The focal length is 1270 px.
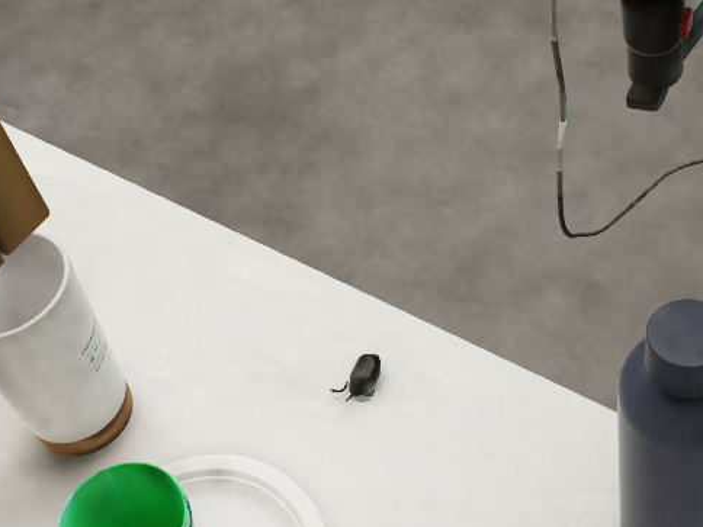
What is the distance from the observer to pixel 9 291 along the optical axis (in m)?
0.869

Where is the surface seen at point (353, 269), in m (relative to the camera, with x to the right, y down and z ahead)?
(0.004, 0.010, 2.106)

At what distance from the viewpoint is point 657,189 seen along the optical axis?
6.883 feet

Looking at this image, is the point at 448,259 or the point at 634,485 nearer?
the point at 634,485

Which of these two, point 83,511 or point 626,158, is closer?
point 83,511

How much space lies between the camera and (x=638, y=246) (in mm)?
2032

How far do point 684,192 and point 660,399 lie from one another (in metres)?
1.510

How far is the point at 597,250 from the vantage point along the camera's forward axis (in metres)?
2.041

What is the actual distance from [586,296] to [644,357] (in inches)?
53.21

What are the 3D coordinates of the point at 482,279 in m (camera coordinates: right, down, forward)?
(0.213, 0.026, 2.046)

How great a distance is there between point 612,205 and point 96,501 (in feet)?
4.762

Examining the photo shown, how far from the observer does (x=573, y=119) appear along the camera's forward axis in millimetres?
2229

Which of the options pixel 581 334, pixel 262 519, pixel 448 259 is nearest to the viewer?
pixel 262 519

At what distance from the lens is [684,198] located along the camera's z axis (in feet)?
6.812

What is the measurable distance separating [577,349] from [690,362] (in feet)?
4.372

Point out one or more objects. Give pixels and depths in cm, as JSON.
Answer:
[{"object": "dark blue bottle", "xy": [664, 433], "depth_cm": 64.2}]

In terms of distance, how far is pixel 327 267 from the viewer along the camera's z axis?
211.7 centimetres

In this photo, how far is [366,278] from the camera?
2.089 m
